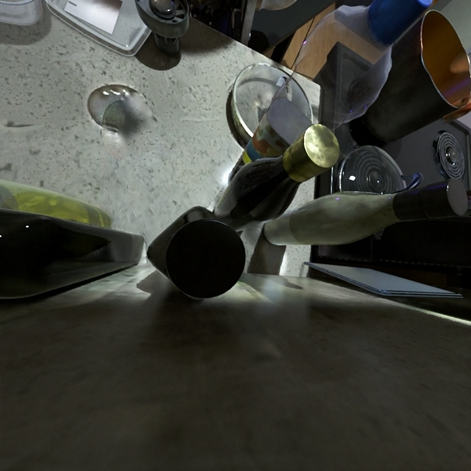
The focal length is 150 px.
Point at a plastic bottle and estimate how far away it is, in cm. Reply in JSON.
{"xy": [342, 40], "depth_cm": 14.4}
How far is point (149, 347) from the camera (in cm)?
7.2
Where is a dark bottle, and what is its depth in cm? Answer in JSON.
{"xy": [84, 248], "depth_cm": 13.1}
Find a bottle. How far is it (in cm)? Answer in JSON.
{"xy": [301, 223], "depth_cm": 24.4}
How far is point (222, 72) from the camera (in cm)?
37.1
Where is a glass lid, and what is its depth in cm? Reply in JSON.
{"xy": [372, 169], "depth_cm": 37.0}
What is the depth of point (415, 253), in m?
0.226
